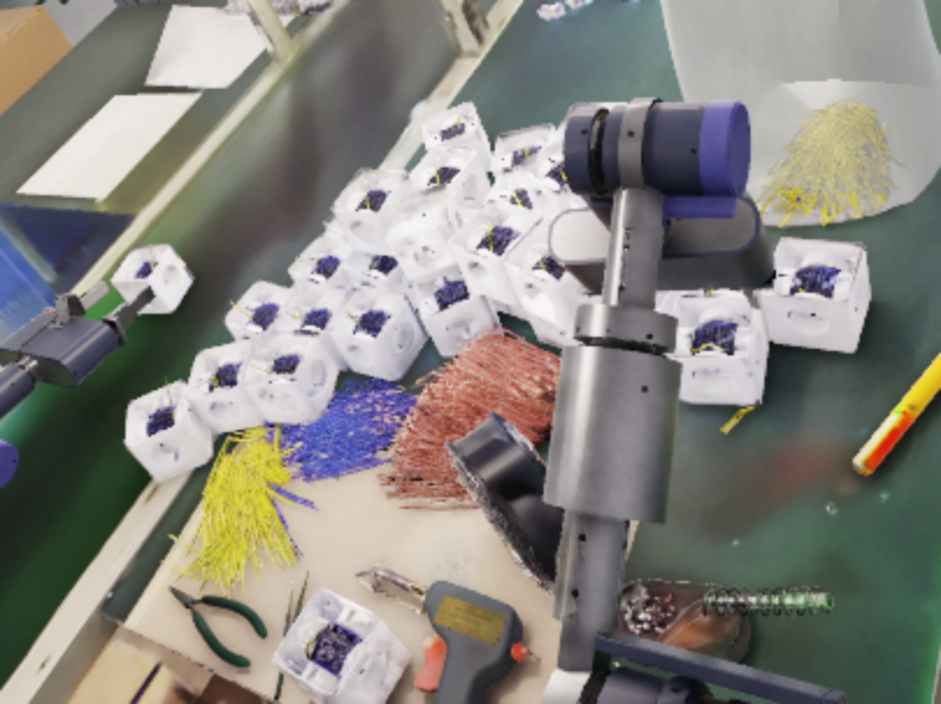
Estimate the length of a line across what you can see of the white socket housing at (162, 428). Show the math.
Real span ≈ 10.6 cm
Endpoints: (145, 395), (185, 471)
Span in pixels = √((185 - 145)² + (471 - 395)²) = 86 px
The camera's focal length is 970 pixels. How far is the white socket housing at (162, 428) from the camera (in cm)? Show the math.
Distance from the camera = focal length · real span / span in pixels = 970 · 10.6 / 86 = 119.6 cm
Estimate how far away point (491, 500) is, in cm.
78.1
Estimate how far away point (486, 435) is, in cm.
83.3
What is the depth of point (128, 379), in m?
1.384
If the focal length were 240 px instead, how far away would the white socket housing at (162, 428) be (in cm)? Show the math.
Distance from the camera = focal length · real span / span in pixels = 240 · 10.6 / 86 = 29.6 cm
